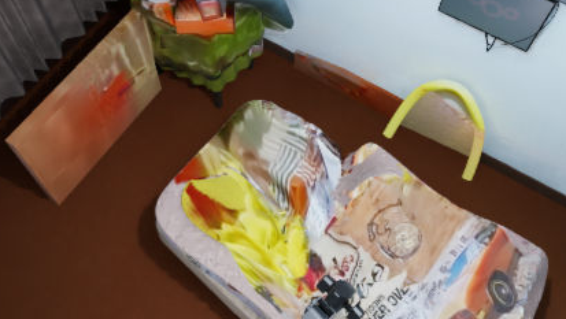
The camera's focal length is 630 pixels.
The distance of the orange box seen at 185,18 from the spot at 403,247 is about 4.7 feet.
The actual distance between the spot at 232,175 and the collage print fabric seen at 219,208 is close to 0.7 feet.
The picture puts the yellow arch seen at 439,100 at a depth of 10.5 feet.
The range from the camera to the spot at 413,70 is 10.4 feet.
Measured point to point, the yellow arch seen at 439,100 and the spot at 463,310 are 3.7 feet apart.
